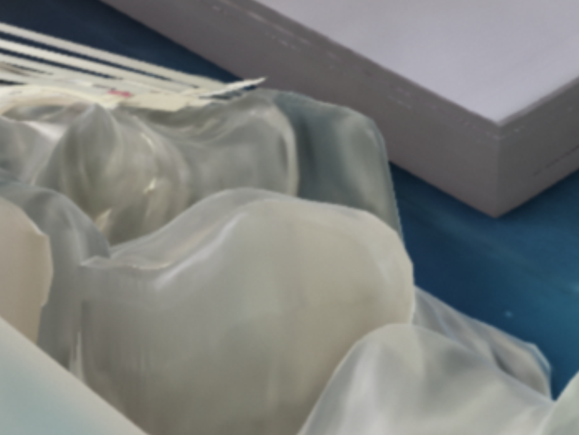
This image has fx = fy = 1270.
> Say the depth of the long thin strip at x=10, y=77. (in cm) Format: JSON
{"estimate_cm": 81.3}
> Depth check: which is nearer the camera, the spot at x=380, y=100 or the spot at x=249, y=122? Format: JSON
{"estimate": "spot at x=249, y=122"}
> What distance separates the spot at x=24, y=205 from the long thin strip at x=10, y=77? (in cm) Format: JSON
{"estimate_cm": 26.6}
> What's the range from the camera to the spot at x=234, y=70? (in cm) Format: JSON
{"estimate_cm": 101.9}
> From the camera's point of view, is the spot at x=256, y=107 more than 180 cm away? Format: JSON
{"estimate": false}
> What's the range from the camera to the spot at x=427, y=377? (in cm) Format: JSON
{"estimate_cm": 44.9}
